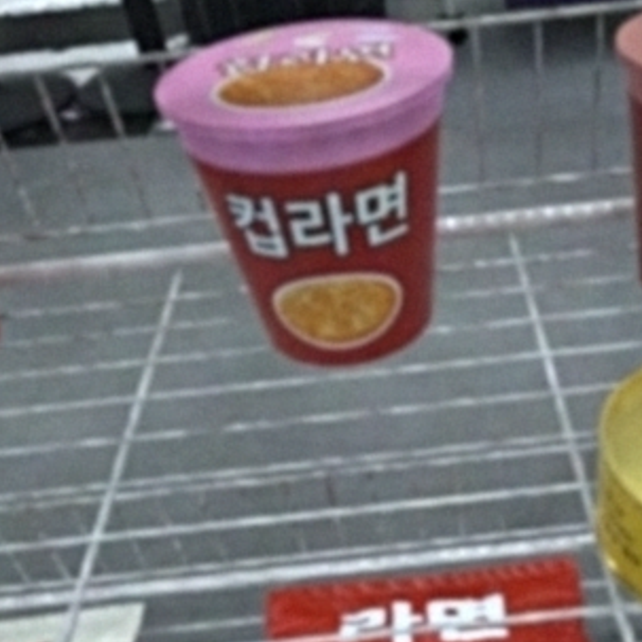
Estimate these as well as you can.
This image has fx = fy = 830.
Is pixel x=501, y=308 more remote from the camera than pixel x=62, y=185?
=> No
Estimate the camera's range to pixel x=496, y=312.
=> 87.9 centimetres
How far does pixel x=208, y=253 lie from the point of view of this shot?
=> 41.6 centimetres
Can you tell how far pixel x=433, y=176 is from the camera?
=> 30.2 centimetres
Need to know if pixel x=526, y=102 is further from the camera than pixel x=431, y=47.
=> Yes
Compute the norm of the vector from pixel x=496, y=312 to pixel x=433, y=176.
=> 59.7 centimetres
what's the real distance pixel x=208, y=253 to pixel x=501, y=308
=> 53.1 centimetres
